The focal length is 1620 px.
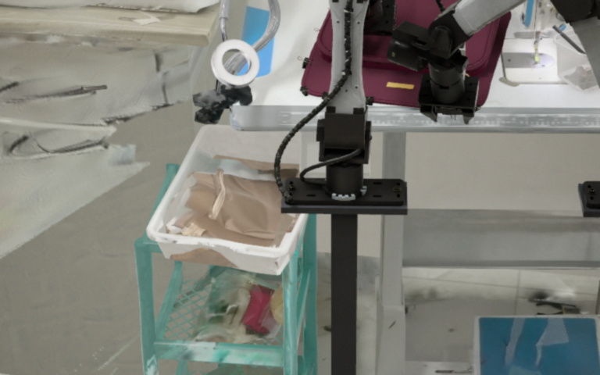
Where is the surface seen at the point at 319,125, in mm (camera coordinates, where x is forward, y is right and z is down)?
(2659, 33, -102)

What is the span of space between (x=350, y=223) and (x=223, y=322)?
1.777 feet

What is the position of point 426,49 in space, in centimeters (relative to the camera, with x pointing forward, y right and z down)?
(272.0, 21.2, -23.2)

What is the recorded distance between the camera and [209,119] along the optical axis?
9.831 ft

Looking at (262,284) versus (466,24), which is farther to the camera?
(262,284)

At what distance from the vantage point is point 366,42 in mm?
3079

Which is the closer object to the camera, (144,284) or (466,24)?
(466,24)

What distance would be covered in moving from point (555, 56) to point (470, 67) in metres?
0.205

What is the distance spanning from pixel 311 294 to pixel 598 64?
38.38 inches

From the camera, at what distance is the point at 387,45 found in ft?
10.066

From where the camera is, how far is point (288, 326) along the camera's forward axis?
3.035m

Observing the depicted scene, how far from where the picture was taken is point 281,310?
3.210 metres

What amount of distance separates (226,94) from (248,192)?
197 mm

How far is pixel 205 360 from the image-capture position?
3116mm

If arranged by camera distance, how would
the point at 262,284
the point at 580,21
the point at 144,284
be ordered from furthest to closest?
1. the point at 262,284
2. the point at 144,284
3. the point at 580,21

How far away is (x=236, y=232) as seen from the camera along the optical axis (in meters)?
2.917

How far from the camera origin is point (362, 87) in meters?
2.641
